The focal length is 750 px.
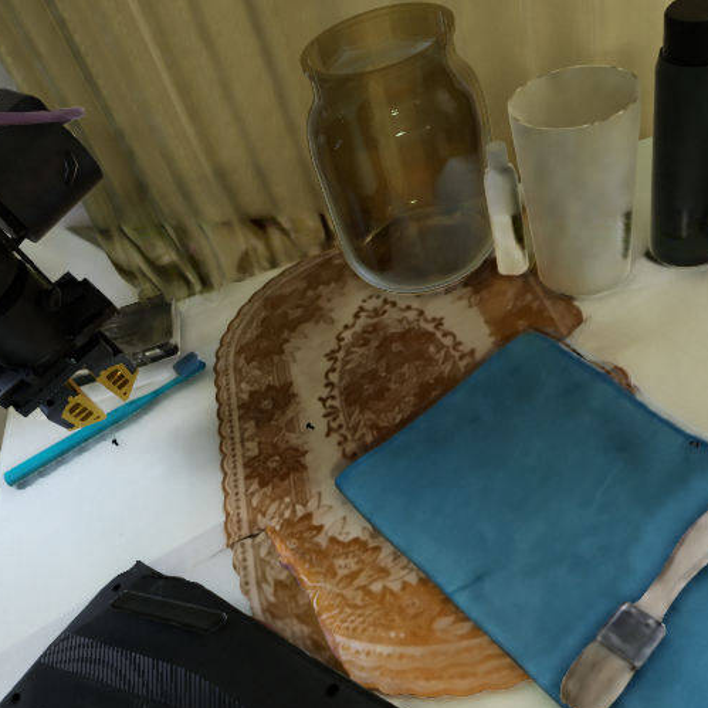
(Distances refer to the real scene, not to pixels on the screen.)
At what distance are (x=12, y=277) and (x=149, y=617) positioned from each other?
221 millimetres

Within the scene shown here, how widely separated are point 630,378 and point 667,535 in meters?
0.13

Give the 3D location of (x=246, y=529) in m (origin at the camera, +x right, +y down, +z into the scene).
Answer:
(-0.073, 0.120, 0.505)

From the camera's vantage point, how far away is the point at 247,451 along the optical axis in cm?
55.7

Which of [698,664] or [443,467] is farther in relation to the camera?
[443,467]

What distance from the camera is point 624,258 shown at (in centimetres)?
57.0

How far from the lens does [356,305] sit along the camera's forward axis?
2.132ft

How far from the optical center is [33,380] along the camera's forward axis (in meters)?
0.49

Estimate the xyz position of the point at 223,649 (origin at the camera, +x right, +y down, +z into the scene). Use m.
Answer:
(-0.074, 0.168, 0.418)

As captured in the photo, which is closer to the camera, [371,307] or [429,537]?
[429,537]

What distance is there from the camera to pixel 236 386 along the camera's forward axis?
2.014 feet

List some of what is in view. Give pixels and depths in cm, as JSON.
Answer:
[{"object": "teal toothbrush", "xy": [63, 449], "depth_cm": 60.2}, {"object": "tall white cup", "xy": [600, 126], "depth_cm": 48.0}, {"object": "wooden paintbrush", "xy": [643, 626], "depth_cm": 37.7}]

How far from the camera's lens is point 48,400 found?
1.683ft

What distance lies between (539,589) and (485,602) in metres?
0.03

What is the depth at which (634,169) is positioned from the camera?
0.52 m

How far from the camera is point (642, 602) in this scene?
0.39m

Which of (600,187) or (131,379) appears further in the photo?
(131,379)

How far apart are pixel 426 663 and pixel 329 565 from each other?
91mm
